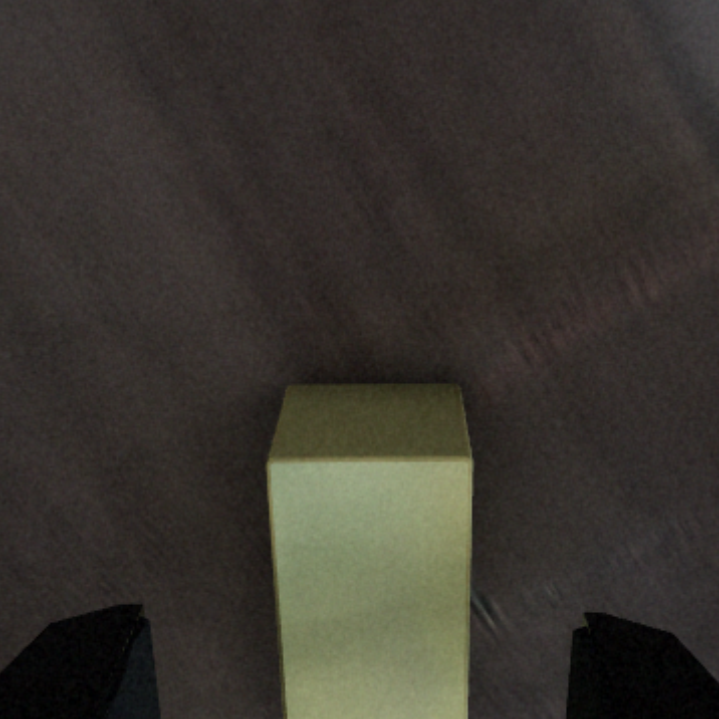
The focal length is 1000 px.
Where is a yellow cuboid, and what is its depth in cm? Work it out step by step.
Location: (348, 629)
Endpoints: (275, 591), (469, 591)
Span in the image = 469 - 275 = 194 px
True span ≈ 2.8 cm
Distance from the camera = focal length * true span / span in the image = 1000 * 2.8 / 194 = 14.4 cm
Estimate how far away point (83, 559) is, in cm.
17.6
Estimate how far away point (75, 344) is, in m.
0.160
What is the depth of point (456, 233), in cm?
15.3
